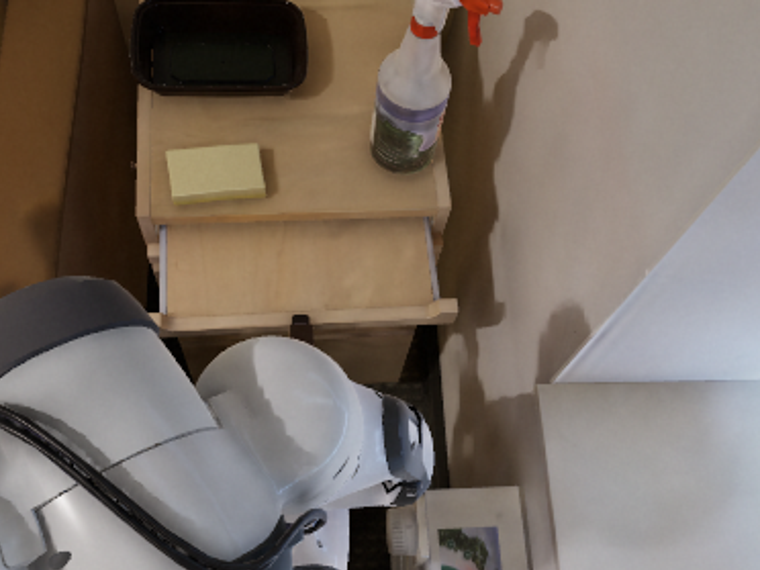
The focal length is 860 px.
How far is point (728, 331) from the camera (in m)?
0.877
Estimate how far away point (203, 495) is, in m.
0.402
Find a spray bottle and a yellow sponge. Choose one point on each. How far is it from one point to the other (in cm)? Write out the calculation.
Spray bottle: pixel (417, 92), depth ≈ 97.7 cm
Yellow sponge: pixel (213, 172), depth ≈ 106.1 cm
Difference in the image plane ≈ 26.3 cm
Depth difference = 106.1 - 97.7 = 8.4 cm
Distance = √(difference in the image plane² + depth difference²) = √(26.3² + 8.4²) = 27.6 cm
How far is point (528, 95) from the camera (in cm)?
108.4
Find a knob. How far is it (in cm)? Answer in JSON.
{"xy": [397, 538], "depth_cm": 108.2}
